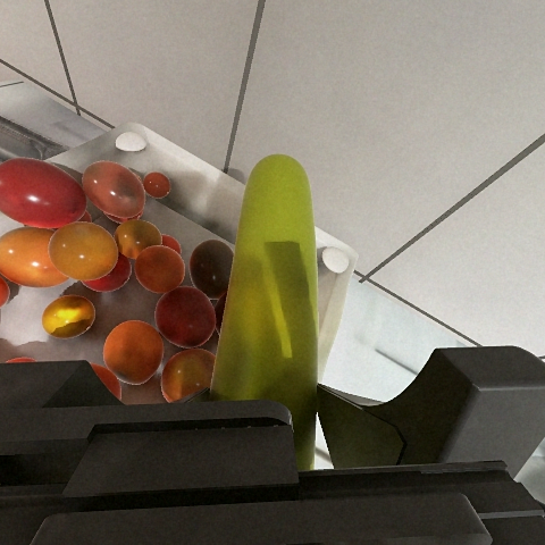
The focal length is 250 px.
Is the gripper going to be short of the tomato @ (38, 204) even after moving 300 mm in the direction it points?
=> Nope.
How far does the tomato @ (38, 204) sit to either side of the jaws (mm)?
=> 220 left
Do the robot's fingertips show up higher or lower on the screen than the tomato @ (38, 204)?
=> Lower.
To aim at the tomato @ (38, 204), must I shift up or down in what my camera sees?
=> up
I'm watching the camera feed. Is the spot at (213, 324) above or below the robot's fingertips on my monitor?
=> Above.
